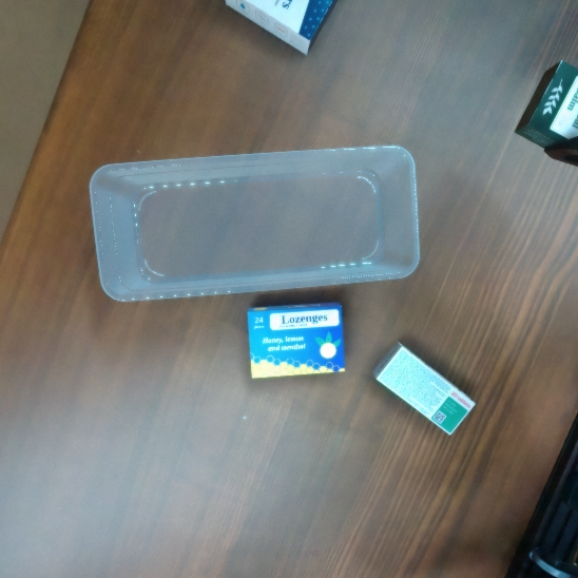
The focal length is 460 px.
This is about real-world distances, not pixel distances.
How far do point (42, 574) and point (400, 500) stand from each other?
0.455 meters

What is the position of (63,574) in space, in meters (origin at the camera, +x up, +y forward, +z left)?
(-0.354, 0.583, 0.279)

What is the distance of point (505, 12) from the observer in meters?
0.534

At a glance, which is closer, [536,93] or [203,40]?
[536,93]

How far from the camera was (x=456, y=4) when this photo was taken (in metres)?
0.530

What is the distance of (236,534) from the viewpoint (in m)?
0.588

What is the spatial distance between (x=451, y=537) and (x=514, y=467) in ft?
0.400

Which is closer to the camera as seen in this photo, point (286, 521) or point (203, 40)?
point (203, 40)

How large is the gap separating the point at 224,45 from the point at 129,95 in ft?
0.402

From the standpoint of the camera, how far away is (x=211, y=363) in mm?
563

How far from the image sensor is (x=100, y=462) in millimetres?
570

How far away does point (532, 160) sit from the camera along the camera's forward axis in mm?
554

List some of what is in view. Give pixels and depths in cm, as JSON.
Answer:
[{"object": "clear plastic container", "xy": [309, 210], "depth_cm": 54.6}, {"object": "white box", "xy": [422, 390], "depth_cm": 55.2}]

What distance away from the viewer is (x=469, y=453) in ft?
1.939

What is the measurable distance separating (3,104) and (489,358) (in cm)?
60.2

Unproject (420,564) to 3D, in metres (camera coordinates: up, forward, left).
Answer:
(-0.360, 0.604, -0.172)

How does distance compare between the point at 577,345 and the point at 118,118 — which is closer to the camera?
the point at 118,118

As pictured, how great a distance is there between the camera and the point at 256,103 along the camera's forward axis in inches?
20.96
